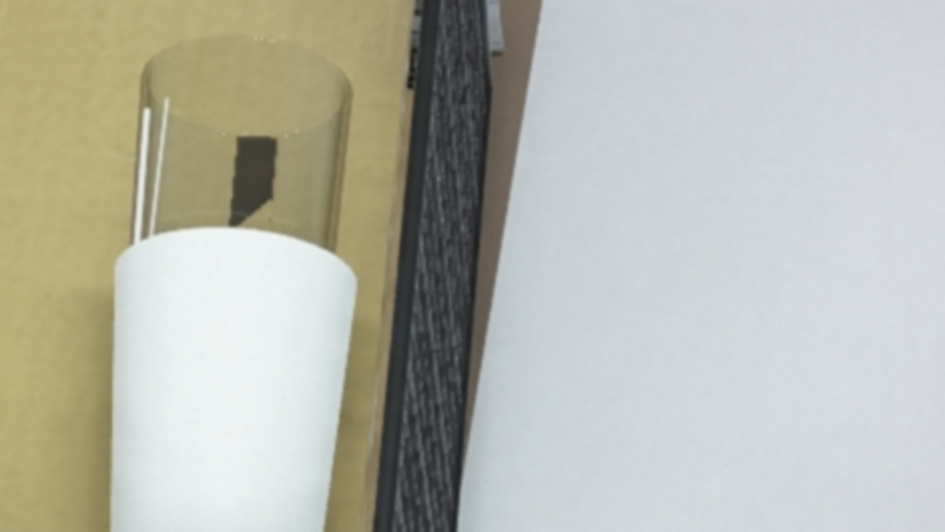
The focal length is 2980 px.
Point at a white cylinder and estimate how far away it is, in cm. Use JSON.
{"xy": [195, 386], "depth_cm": 83.7}
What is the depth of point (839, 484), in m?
1.036
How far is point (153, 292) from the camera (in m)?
0.854
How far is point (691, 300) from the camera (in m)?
1.076
